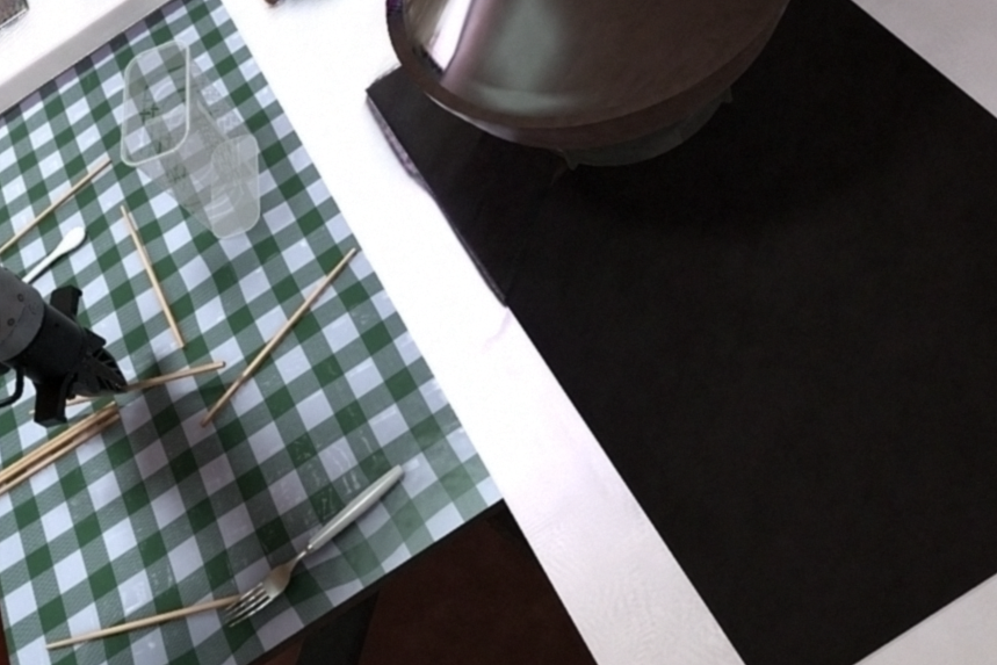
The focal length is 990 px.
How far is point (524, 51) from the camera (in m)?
0.769
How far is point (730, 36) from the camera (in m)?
0.738
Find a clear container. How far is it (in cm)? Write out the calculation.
Location: (228, 202)
Edges: (127, 64), (247, 230)
Size in the image = √((247 − 127)² + (230 − 64)²) = 205 px
True size ≈ 21.6 cm
Depth = focal length × true size / size in the image = 990 × 21.6 / 205 = 104.3 cm
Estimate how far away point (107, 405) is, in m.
1.059
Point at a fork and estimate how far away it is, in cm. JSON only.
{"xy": [275, 585], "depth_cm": 89.7}
